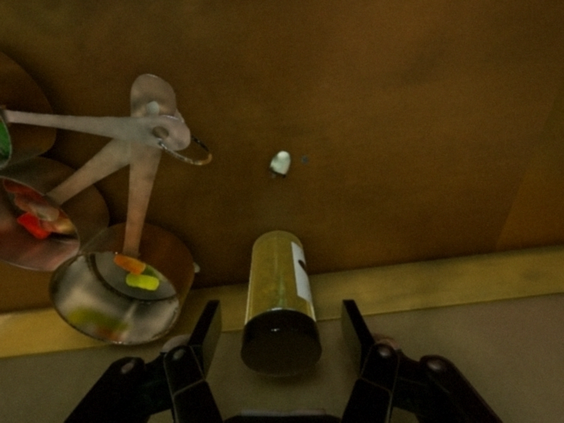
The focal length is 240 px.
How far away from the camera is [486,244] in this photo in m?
0.212

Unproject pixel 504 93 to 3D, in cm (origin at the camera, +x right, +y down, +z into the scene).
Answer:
(13.8, -7.3, 15.1)

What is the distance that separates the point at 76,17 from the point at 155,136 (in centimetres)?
7.8

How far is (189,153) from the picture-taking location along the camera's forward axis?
0.531ft

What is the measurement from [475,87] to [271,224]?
0.159m

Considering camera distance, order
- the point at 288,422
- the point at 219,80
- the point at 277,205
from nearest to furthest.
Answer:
the point at 288,422 → the point at 219,80 → the point at 277,205

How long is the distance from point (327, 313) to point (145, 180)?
0.154 m

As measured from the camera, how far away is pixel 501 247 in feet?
0.703

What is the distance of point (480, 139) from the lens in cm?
16.5

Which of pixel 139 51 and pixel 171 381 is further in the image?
pixel 139 51

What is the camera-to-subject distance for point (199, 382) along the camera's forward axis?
0.086 metres

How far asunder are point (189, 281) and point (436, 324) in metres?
0.183

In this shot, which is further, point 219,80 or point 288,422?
point 219,80

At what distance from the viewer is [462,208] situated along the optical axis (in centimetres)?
19.3

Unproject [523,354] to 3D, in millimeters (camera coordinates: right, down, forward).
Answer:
(151, 89, 152)

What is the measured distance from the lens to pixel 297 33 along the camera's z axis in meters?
0.132

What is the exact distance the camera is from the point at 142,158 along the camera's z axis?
0.122 metres

